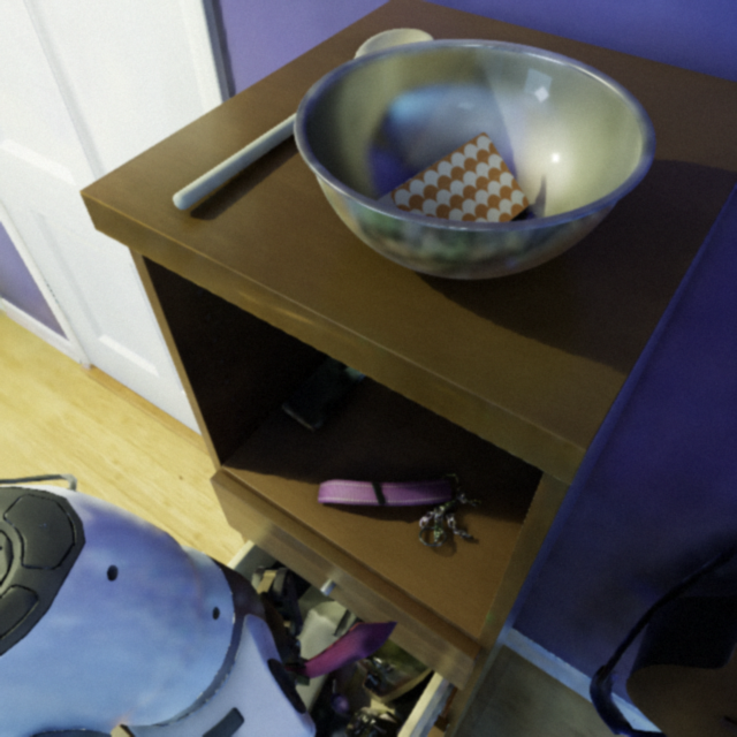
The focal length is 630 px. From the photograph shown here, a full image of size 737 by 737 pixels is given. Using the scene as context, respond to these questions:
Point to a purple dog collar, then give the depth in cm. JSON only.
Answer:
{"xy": [336, 487], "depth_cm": 68.2}

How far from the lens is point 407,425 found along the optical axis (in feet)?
2.499

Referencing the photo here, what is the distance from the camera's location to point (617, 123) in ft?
1.190

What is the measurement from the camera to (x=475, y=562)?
652mm

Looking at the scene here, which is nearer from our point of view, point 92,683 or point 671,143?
point 92,683

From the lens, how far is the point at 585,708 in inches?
60.97

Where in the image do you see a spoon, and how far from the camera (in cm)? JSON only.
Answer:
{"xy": [207, 180], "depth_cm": 41.7}

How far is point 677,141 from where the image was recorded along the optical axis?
18.23 inches

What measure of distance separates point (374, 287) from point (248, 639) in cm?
20.3

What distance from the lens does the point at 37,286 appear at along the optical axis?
6.762 ft

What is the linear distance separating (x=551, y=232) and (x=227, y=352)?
413 millimetres

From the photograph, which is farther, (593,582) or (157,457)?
(157,457)

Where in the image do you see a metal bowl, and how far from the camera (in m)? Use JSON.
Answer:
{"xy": [417, 103], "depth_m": 0.419}

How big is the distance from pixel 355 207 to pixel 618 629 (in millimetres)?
1255

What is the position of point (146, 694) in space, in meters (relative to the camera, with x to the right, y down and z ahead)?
(-0.094, 0.139, 0.269)

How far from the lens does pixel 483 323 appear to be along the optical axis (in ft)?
1.148

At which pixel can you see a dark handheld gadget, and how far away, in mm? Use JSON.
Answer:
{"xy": [319, 403], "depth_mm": 766}

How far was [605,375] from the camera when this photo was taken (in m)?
0.325

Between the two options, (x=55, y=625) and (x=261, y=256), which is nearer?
(x=55, y=625)

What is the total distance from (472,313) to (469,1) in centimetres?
43.0

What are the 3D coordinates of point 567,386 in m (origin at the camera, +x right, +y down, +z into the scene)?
(0.101, 0.009, 0.321)
